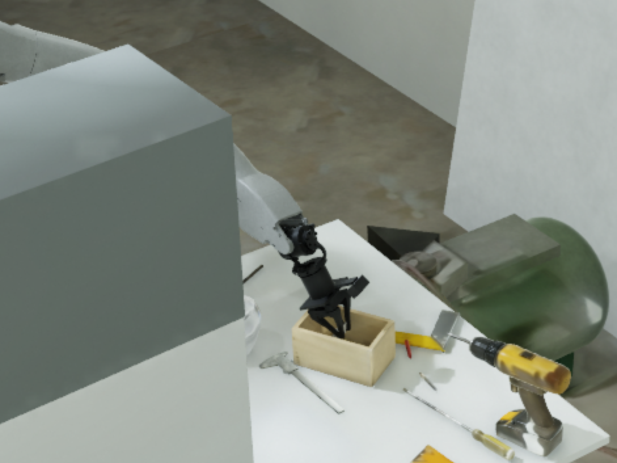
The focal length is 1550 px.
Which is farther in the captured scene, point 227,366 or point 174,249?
point 227,366

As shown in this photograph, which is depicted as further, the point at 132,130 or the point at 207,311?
the point at 207,311

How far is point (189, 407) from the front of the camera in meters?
2.52

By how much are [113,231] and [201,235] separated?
6.30 inches

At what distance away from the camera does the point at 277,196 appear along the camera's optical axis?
3111 mm

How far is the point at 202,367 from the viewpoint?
8.205ft

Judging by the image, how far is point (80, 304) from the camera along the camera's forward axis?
2293 mm

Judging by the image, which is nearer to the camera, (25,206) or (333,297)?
(25,206)

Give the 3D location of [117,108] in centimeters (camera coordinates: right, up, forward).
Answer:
(-28.8, 18.5, 233.8)

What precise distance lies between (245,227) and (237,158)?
143 mm

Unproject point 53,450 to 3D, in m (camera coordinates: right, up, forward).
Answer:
(-0.392, -0.336, 2.386)

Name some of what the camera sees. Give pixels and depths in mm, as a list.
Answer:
- yellow cordless drill (533, 432): 2920 mm
- yellow screwdriver (508, 451): 2915 mm
- try square (449, 322): 3276 mm
- grey caliper (270, 362): 3200 mm

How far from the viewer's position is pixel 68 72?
8.011 ft

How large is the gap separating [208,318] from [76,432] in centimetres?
27.1

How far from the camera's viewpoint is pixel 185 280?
7.858 feet

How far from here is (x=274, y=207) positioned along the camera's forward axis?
121.34 inches

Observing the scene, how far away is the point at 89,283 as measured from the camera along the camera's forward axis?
90.01 inches

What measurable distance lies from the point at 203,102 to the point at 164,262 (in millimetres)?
249
